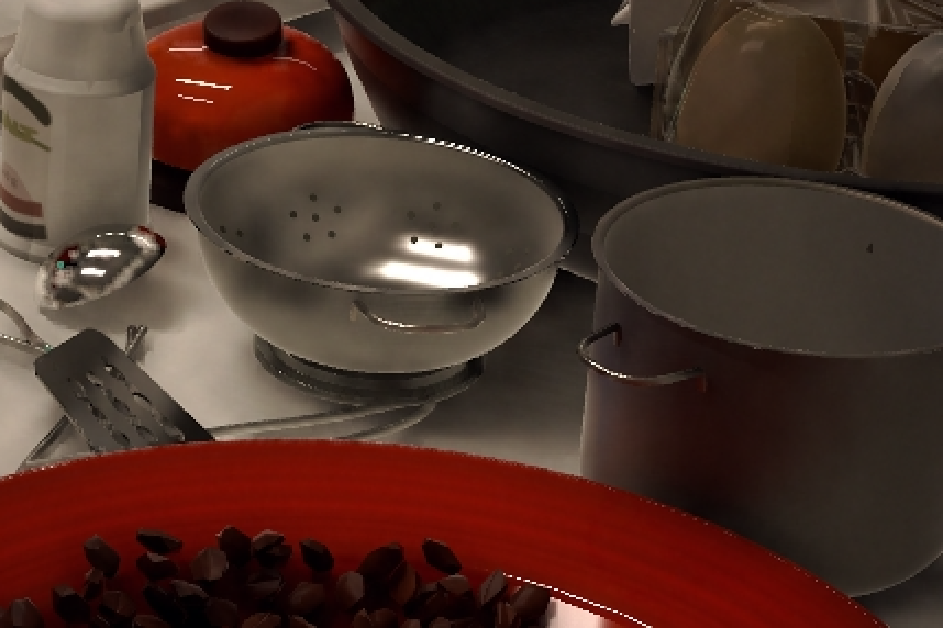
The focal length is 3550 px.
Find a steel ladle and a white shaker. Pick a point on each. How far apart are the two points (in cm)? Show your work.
Steel ladle: pixel (86, 266), depth ≈ 89.7 cm
White shaker: pixel (51, 143), depth ≈ 91.7 cm
Difference across the image ≈ 3.4 cm
Depth difference = 91.7 - 89.7 = 2.0 cm
Distance = √(difference across the image² + depth difference²) = √(3.4² + 2.0²) = 3.9 cm
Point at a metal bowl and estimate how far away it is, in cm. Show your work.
Location: (385, 238)
Edges: (197, 235), (544, 297)
Size in pixels = √((544 - 197)² + (297 - 235)²) = 352 px
Real size ≈ 8.6 cm
Depth = focal length · real size / size in pixels = 3550 · 8.6 / 352 = 86.7 cm
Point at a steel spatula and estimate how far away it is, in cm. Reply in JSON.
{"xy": [49, 365], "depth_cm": 85.5}
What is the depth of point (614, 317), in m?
0.794
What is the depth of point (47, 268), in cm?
90.5
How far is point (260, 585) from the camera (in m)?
0.763
